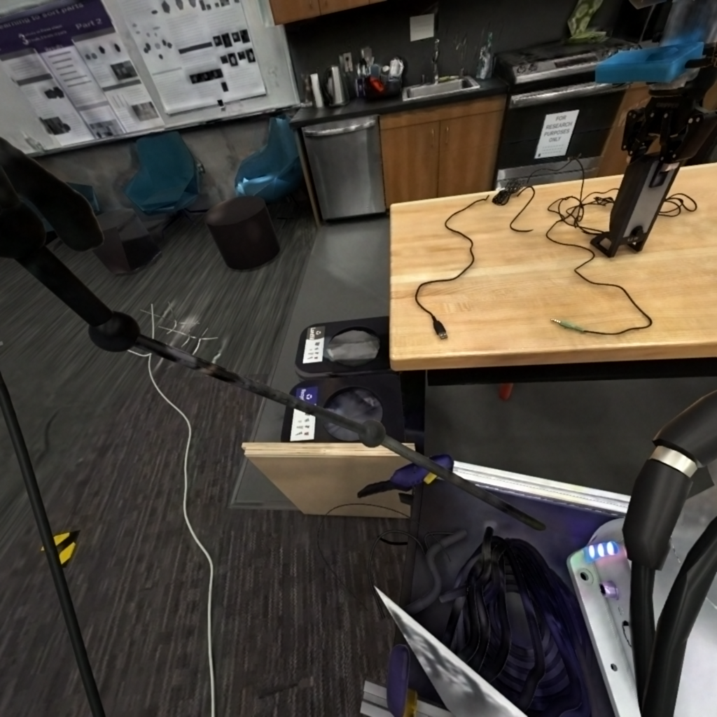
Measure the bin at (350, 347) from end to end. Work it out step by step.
True size ≈ 19.9 cm
Opposite edges: (329, 342), (377, 353)
Size in the image = √((377 − 329)² + (353 − 342)²) = 49 px
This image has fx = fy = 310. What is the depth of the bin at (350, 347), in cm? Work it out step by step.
Depth = focal length × true size / size in the image = 310 × 19.9 / 49 = 125.9 cm
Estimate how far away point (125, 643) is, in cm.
111.2
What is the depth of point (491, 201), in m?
0.832
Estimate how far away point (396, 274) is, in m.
0.684
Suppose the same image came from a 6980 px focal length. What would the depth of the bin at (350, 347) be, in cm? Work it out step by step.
Depth = focal length × true size / size in the image = 6980 × 19.9 / 49 = 2834.7 cm
